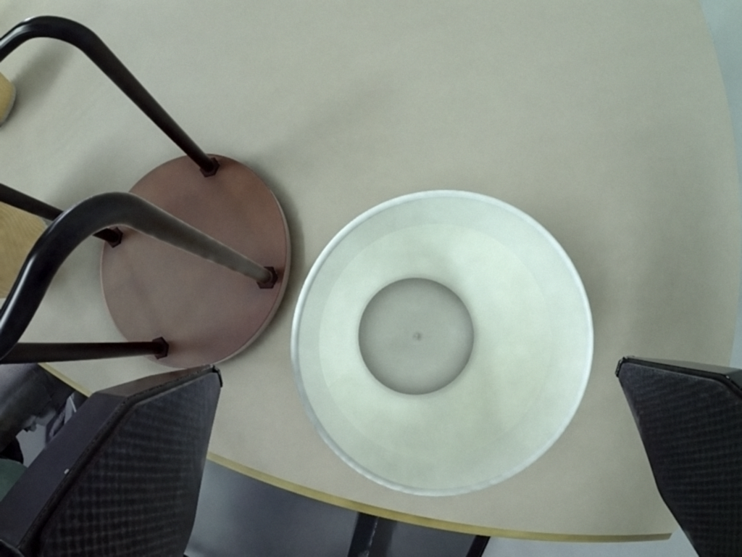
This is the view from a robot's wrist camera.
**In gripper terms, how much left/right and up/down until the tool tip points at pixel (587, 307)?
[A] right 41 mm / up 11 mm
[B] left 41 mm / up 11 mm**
A

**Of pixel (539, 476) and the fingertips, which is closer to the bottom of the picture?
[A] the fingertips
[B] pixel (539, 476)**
B

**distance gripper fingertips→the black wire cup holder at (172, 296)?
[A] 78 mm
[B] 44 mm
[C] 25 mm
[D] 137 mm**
D

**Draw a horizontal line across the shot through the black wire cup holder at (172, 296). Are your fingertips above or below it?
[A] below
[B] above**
A

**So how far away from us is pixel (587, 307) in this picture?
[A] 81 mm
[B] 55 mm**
A

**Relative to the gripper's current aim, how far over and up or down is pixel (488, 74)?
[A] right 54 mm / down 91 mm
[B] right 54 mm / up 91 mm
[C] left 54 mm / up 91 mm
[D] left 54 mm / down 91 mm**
B

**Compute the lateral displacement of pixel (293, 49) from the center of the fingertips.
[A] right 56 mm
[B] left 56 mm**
B

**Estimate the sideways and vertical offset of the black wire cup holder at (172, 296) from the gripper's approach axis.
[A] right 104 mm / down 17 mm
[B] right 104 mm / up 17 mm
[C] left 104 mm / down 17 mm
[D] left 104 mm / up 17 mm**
C

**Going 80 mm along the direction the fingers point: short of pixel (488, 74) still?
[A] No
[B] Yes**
B

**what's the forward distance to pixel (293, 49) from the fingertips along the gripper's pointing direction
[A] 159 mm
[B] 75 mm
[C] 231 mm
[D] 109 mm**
A

